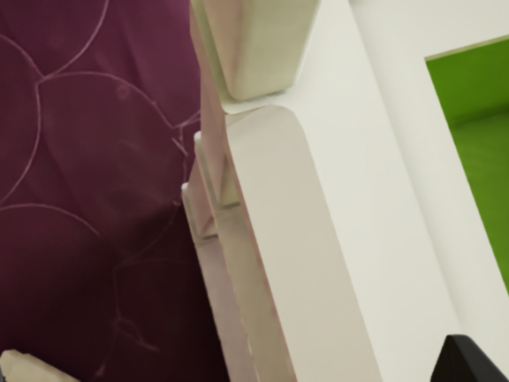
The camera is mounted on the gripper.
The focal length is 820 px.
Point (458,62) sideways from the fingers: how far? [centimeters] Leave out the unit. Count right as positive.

11.3

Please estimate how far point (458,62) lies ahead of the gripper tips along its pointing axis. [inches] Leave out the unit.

8.4

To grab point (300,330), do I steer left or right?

right

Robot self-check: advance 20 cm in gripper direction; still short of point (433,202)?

No

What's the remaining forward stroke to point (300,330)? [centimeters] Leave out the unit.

6.3

